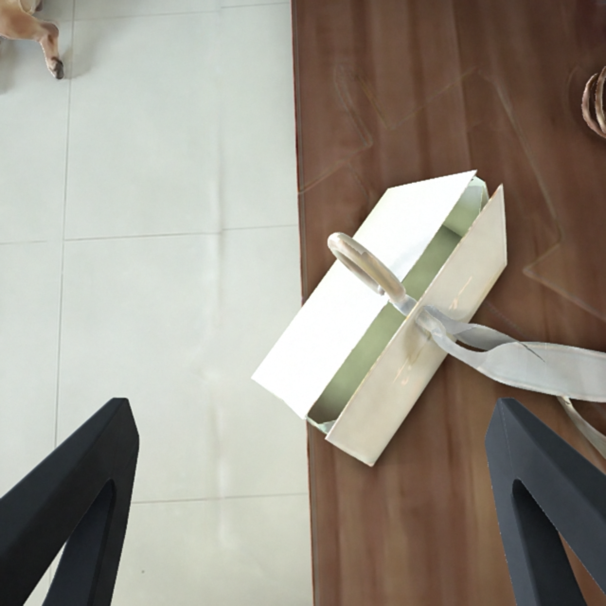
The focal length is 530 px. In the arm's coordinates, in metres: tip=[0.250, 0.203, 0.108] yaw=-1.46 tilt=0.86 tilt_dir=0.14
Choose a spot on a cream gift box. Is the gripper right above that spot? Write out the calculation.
Cream gift box: at (354, 359)
Going straight down, the gripper lands at: (319, 412)
Error right in the image ~ 0.018 m
Error up in the image ~ 0.027 m
Image right, in the arm's axes = (cos(yaw), sin(yaw)) = (cos(-1.46), sin(-1.46)) = (0.111, -0.994)
Image up, in the arm's axes = (-sin(yaw), cos(yaw)) = (0.994, 0.111)
Move = error right * image right + error up * image up = 0.018 * (0.111, -0.994) + 0.027 * (0.994, 0.111) = (0.029, -0.015) m
Target = tip + move = (0.250, 0.203) + (0.029, -0.015) = (0.279, 0.188) m
Length of the move = sqrt(0.029**2 + (-0.015)**2) = 0.033 m
Lined up (within 0.02 m)? 0.033 >= 0.02, so no
